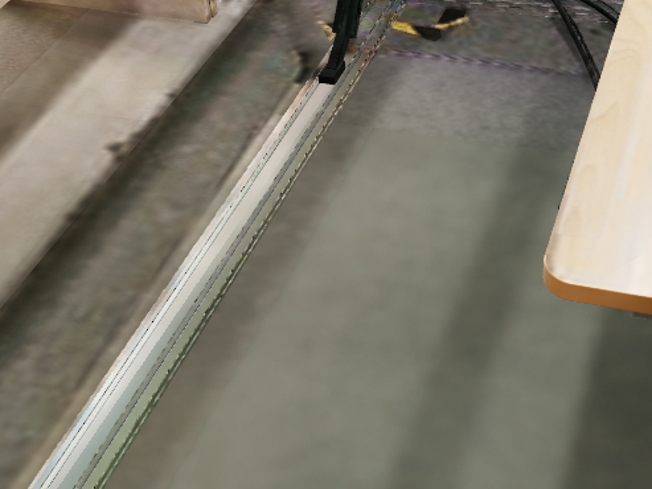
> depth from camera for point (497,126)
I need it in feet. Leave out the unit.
5.9
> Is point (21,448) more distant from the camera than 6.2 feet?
no
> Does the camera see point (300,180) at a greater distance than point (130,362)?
yes
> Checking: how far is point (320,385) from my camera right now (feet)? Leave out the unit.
4.6
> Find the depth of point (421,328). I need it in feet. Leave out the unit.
4.8
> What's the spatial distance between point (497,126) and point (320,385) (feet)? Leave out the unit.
2.1
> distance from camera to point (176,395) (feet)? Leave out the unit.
4.6
